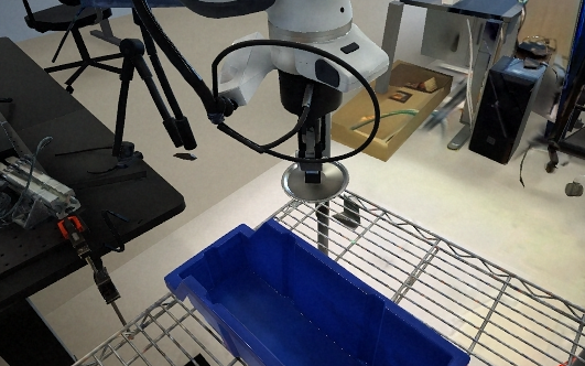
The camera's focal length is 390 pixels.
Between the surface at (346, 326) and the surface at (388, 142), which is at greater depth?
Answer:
surface at (388, 142)
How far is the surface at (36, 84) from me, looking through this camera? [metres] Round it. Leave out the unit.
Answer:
1.1
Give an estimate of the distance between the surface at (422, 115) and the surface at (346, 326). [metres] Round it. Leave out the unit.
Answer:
2.0
